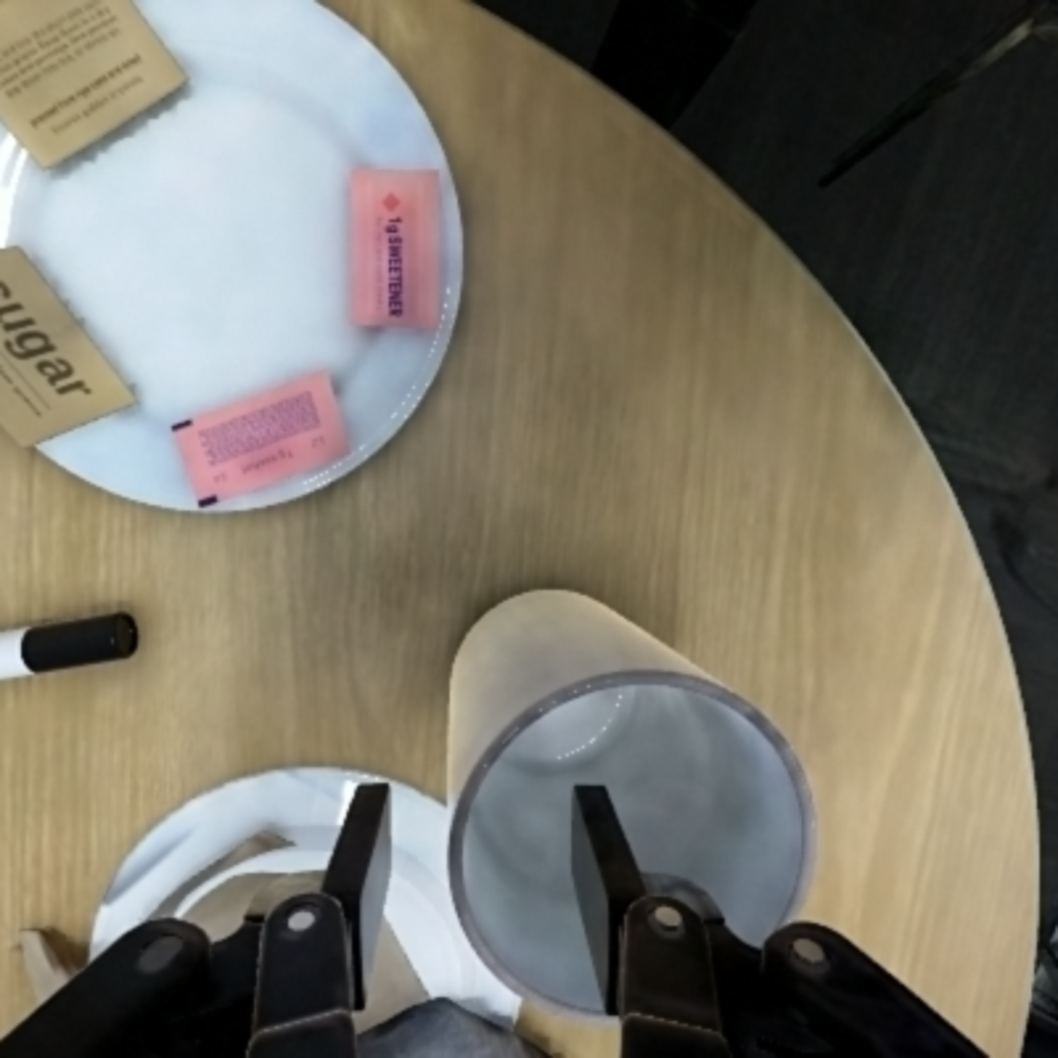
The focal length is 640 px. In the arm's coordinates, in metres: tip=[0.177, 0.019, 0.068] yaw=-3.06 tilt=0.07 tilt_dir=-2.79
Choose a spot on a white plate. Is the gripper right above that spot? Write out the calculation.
White plate: at (276, 122)
Spot straight below the gripper: (468, 726)
Offset right in the image: about -0.068 m
Offset up in the image: about 0.203 m
Image right, in the arm's axes = (cos(yaw), sin(yaw)) = (cos(-3.06), sin(-3.06)) = (-0.997, -0.082)
Image up, in the arm's axes = (-sin(yaw), cos(yaw)) = (0.082, -0.997)
Move = offset right * image right + offset up * image up = -0.068 * (-0.997, -0.082) + 0.203 * (0.082, -0.997) = (0.084, -0.197) m
Goal = tip + move = (0.177, 0.019) + (0.084, -0.197) = (0.261, -0.178) m
Distance to move = sqrt(0.084^2 + (-0.197)^2) = 0.214 m
Lined up (within 0.02 m)? 0.214 >= 0.02, so no
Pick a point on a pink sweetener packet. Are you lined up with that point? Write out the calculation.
Pink sweetener packet: at (395, 279)
Spot straight below the gripper: (468, 726)
Offset right in the image: about -0.024 m
Offset up in the image: about 0.144 m
Image right, in the arm's axes = (cos(yaw), sin(yaw)) = (cos(-3.06), sin(-3.06)) = (-0.997, -0.082)
Image up, in the arm's axes = (-sin(yaw), cos(yaw)) = (0.082, -0.997)
Move = offset right * image right + offset up * image up = -0.024 * (-0.997, -0.082) + 0.144 * (0.082, -0.997) = (0.036, -0.142) m
Goal = tip + move = (0.177, 0.019) + (0.036, -0.142) = (0.213, -0.123) m
Distance to move = sqrt(0.036^2 + (-0.142)^2) = 0.146 m
Lined up (within 0.02 m)? 0.146 >= 0.02, so no
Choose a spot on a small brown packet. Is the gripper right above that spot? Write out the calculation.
Small brown packet: at (43, 101)
Spot straight below the gripper: (468, 726)
Offset right in the image: about -0.144 m
Offset up in the image: about 0.201 m
Image right, in the arm's axes = (cos(yaw), sin(yaw)) = (cos(-3.06), sin(-3.06)) = (-0.997, -0.082)
Image up, in the arm's axes = (-sin(yaw), cos(yaw)) = (0.082, -0.997)
Move = offset right * image right + offset up * image up = -0.144 * (-0.997, -0.082) + 0.201 * (0.082, -0.997) = (0.160, -0.189) m
Goal = tip + move = (0.177, 0.019) + (0.160, -0.189) = (0.337, -0.170) m
Distance to move = sqrt(0.160^2 + (-0.189)^2) = 0.248 m
Lined up (within 0.02 m)? 0.248 >= 0.02, so no
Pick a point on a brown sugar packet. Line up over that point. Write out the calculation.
Brown sugar packet: at (17, 334)
Spot straight below the gripper: (468, 726)
Offset right in the image: about -0.160 m
Offset up in the image: about 0.122 m
Image right, in the arm's axes = (cos(yaw), sin(yaw)) = (cos(-3.06), sin(-3.06)) = (-0.997, -0.082)
Image up, in the arm's axes = (-sin(yaw), cos(yaw)) = (0.082, -0.997)
Move = offset right * image right + offset up * image up = -0.160 * (-0.997, -0.082) + 0.122 * (0.082, -0.997) = (0.170, -0.109) m
Goal = tip + move = (0.177, 0.019) + (0.170, -0.109) = (0.347, -0.090) m
Distance to move = sqrt(0.170^2 + (-0.109)^2) = 0.202 m
Lined up already (within 0.02 m)? 0.202 >= 0.02, so no
